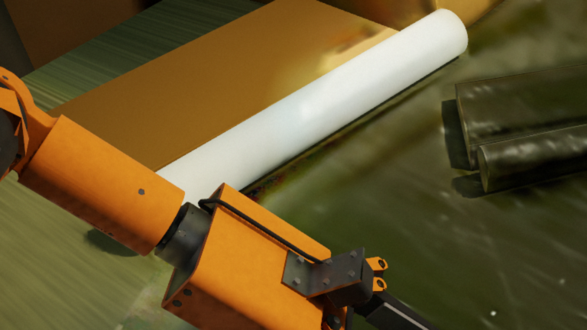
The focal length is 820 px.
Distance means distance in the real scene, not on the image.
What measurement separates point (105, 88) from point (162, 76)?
0.268 ft

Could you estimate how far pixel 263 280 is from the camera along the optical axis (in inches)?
18.04

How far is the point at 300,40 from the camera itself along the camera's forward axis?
44.26 inches

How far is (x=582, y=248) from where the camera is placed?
0.756m

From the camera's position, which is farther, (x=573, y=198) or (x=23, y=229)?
(x=23, y=229)

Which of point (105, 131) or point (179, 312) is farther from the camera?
point (105, 131)

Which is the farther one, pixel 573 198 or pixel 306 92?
pixel 306 92

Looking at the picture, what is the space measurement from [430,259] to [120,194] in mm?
420

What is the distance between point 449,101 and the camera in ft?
3.290

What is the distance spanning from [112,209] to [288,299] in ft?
0.357

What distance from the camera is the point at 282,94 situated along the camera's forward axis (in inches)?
39.86

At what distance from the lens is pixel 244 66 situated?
1.097 metres

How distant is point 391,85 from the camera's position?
1003 mm

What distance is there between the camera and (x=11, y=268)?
3.020ft

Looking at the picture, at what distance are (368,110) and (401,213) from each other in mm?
196

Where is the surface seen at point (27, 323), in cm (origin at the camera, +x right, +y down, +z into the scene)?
(-27.0, 16.1, 83.9)

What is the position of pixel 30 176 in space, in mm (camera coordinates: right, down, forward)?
(-138, 6, 432)

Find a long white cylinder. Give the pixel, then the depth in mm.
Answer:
[431,43], 1025 mm
